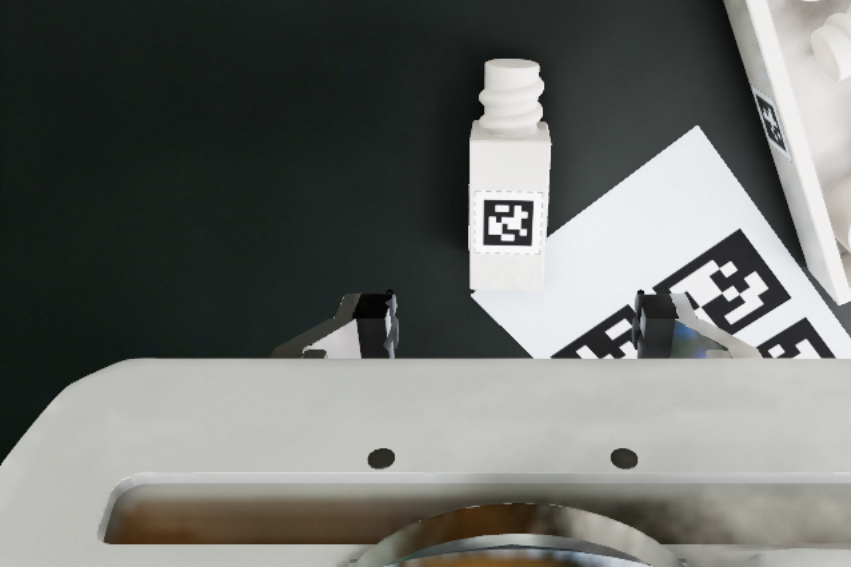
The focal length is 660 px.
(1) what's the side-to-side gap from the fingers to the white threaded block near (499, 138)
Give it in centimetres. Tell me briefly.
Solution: Estimate: 0.6 cm left.
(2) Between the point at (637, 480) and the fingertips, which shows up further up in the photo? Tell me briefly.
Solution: The fingertips are further up in the photo.
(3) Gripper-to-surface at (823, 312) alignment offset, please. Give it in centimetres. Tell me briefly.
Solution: 14.6 cm right and 5.6 cm down in the gripper frame.
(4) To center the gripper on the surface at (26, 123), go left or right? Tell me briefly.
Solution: Looks like left.
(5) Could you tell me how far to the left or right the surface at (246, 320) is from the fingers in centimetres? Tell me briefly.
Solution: About 12.7 cm left.
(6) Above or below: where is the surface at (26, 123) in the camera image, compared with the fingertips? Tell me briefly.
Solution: In the camera image, the surface at (26, 123) is above the fingertips.
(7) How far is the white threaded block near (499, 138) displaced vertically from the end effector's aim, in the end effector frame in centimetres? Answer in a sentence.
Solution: Jog 3.6 cm up.
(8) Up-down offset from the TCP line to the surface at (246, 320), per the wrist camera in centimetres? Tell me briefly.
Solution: 6.0 cm down in the tool frame.
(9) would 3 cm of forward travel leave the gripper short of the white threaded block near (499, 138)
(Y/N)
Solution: Y
